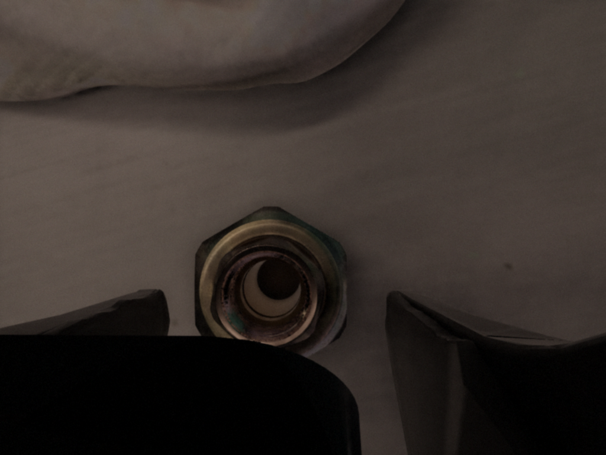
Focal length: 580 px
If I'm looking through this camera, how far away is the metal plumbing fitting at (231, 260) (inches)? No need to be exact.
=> It's roughly 5 inches from the lens.
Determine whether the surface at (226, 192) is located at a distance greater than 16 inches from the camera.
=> No
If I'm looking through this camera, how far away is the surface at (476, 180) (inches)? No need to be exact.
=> Its depth is about 7 inches.
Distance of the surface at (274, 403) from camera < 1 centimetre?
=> No
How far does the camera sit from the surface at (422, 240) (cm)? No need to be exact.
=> The camera is 19 centimetres from the surface at (422, 240).
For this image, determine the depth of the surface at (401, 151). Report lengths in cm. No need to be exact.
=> Roughly 19 centimetres.
